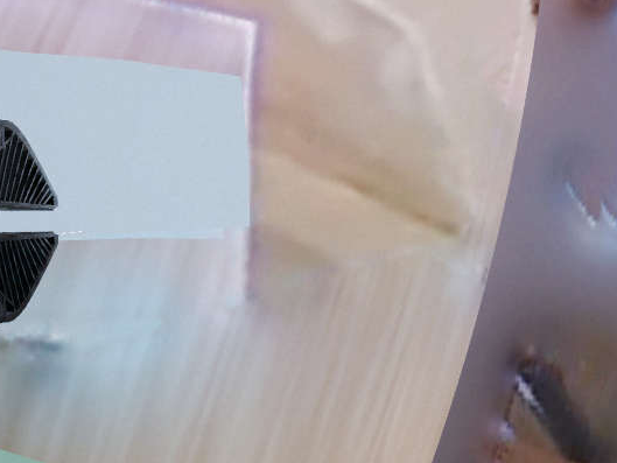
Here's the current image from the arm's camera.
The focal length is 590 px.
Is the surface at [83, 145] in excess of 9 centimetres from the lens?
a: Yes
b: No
a
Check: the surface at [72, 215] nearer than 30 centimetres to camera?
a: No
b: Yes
b
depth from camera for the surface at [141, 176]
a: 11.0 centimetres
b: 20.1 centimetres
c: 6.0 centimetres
b
